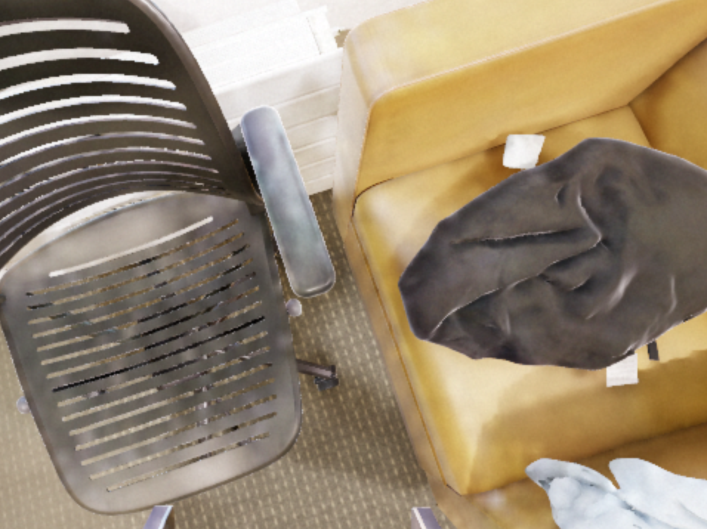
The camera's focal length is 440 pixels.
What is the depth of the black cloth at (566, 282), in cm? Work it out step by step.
Real span ≈ 33.5 cm
Endpoints: (550, 366), (596, 137)
Span in the image = √((596 - 550)² + (366 - 137)²) = 234 px
Depth = focal length · real span / span in the image = 440 · 33.5 / 234 = 63.0 cm
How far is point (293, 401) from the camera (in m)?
0.69
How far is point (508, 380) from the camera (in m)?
0.71
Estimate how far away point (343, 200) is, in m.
0.93
